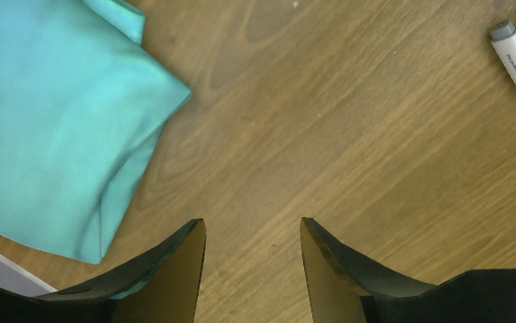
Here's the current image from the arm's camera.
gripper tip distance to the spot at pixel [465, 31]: 155mm
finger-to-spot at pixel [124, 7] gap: 136mm
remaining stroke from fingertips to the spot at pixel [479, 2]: 100mm
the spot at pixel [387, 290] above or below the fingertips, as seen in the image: below
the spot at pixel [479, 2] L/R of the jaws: right
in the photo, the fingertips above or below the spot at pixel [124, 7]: below
